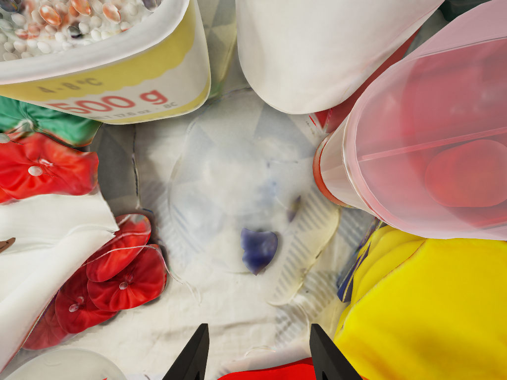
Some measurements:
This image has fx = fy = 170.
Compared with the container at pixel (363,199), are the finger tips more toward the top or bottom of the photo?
bottom
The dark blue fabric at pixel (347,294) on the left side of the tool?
no
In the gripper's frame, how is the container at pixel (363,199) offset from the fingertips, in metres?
right: 0.05 metres, up: 0.06 metres and forward: 0.02 metres
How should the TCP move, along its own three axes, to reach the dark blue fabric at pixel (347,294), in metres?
right: 0.08 metres, down: 0.05 metres and forward: 0.07 metres
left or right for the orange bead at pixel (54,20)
left
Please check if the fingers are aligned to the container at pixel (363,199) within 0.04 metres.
no
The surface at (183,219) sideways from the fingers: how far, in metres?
left: 0.07 metres
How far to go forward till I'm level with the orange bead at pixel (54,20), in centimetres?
about 5 centimetres
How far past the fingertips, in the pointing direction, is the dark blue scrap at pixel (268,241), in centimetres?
about 8 centimetres
